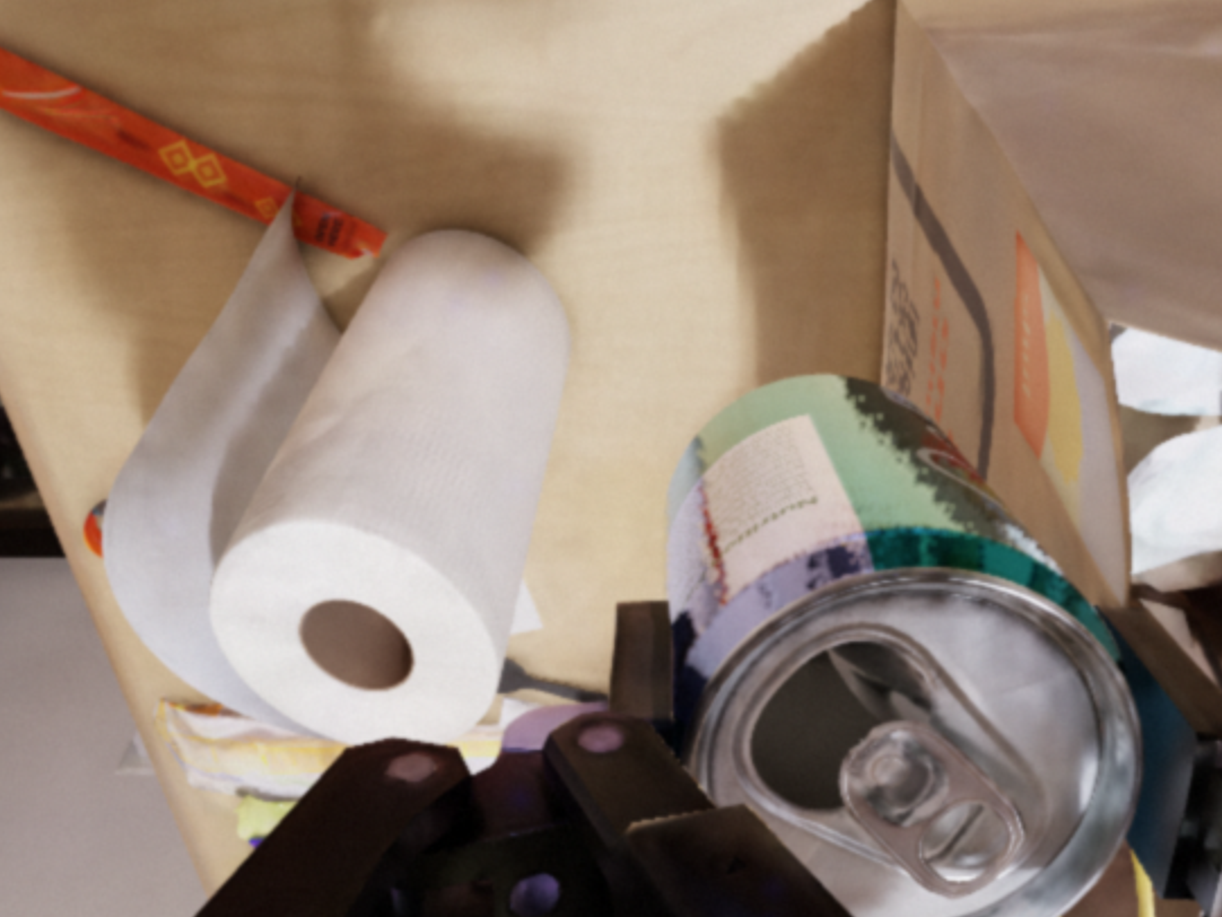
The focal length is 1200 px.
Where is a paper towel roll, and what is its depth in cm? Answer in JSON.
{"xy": [330, 565], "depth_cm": 43.2}
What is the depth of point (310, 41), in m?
0.583
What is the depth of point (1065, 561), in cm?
34.2
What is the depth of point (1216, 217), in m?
0.336
